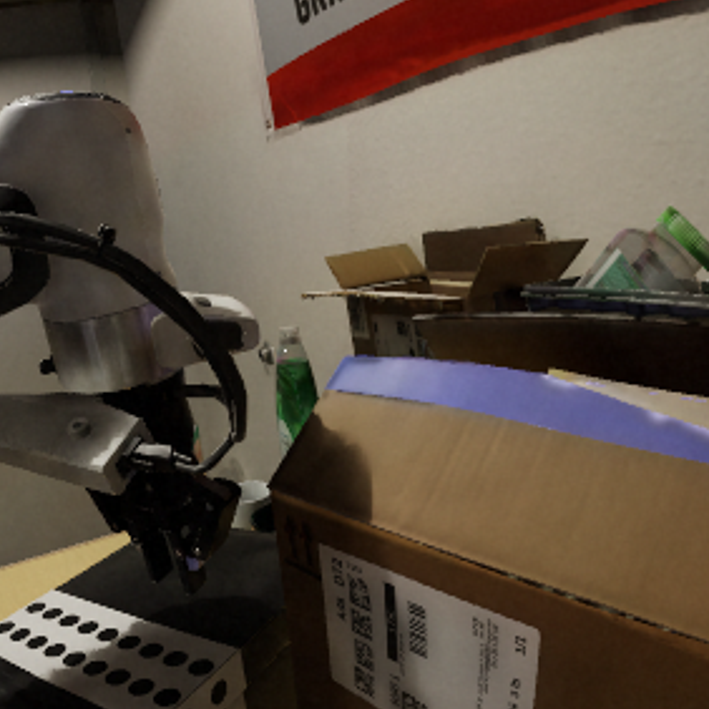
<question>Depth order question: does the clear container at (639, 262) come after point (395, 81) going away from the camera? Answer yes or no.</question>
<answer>No.</answer>
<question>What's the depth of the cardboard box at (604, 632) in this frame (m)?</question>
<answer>Close to 0.232 metres.</answer>
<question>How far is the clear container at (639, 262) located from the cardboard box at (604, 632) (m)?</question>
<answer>It's about 0.323 metres.</answer>
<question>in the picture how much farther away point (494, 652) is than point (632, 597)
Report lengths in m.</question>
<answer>It's 0.051 metres deeper.</answer>
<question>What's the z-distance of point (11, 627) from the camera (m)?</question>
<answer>Point (11, 627) sits about 0.461 metres away.</answer>
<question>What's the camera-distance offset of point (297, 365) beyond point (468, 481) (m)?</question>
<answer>Close to 0.669 metres.</answer>
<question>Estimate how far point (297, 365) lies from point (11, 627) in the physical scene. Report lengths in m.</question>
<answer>0.597 metres</answer>
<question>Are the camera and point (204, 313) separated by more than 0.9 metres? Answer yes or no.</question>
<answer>No.</answer>
